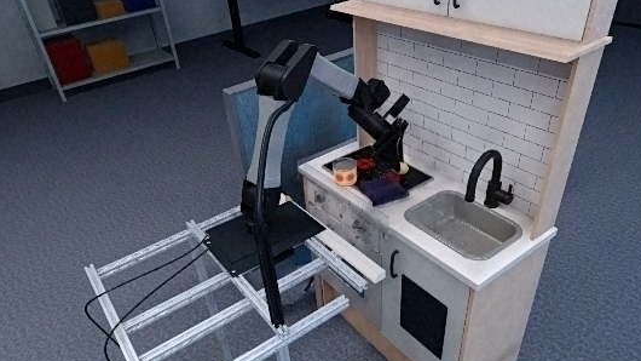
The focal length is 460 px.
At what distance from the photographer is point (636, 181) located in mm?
2256

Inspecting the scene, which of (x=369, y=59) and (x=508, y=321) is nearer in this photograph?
(x=508, y=321)

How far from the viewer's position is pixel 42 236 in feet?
7.311

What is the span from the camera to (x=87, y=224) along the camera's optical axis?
228.8cm

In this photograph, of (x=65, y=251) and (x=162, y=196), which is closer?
(x=65, y=251)

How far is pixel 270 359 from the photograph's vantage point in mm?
1535

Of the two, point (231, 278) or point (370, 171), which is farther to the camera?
point (370, 171)

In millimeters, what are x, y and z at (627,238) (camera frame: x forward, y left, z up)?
(1923, -1258, -241)

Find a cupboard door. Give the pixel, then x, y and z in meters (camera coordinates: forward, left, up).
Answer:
[519, 7], at (0.879, -0.362, 0.312)

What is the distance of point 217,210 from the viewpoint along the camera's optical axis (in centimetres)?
231.1

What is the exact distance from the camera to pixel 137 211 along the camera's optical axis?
235.5 centimetres

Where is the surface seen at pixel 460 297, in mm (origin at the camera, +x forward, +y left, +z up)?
(995, -302, -255)

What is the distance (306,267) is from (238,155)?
476 millimetres

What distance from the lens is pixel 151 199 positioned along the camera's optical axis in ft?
8.014

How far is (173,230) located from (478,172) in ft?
5.241

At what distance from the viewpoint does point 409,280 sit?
3.701 ft

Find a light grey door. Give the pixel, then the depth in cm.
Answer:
[408, 307], 117.8 cm

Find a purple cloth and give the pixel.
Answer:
[373, 189]

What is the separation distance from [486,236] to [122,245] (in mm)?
1668

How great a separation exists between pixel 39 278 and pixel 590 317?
7.226 feet
